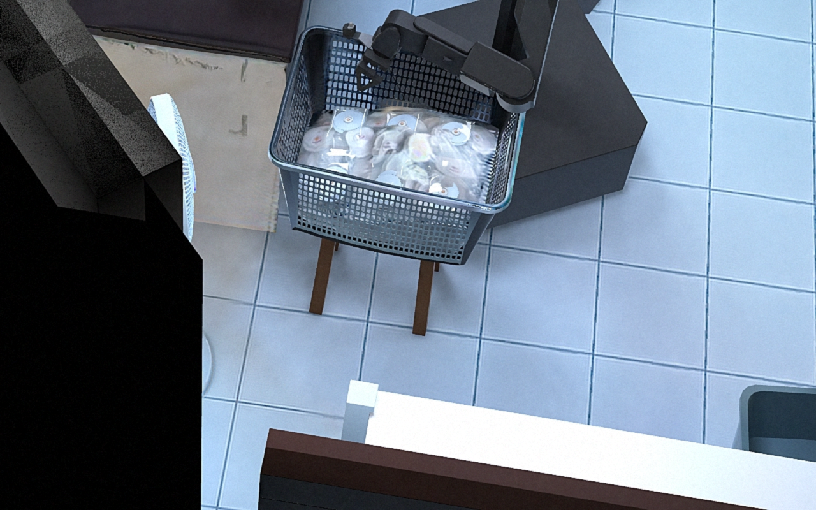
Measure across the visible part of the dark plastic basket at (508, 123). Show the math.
Real span ≈ 57.4 cm
Opposite edges: (276, 118), (513, 184)
Apparent span = √((513 - 276)² + (184 - 118)²) = 246 px
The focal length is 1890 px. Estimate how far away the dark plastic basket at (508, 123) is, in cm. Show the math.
Depth = focal length · real span / apparent span = 1890 · 57.4 / 246 = 441.0 cm
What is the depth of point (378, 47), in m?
4.380
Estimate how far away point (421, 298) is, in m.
4.866
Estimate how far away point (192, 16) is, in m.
4.552
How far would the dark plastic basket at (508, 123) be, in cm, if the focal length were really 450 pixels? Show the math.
Depth = focal length · real span / apparent span = 450 · 57.4 / 246 = 105.0 cm
